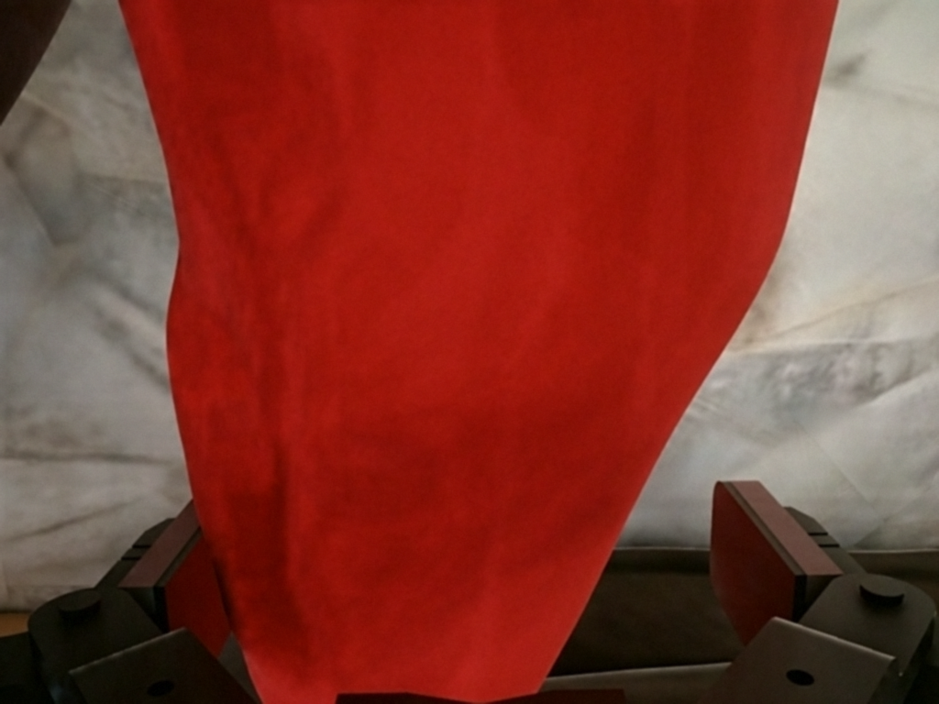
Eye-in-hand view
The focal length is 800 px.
Question: Align with point [807, 130]: left or right? Return JSON.
Answer: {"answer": "right"}

Question: Need the vertical delta between the gripper's pointing axis and point [807, 130] in gripper coordinates. I need it in mm. Return JSON. Count down as positive.
Answer: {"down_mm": -72}

Question: Point [807, 130] is how far from the camera (mm)? Return JSON.
Answer: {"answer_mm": 150}

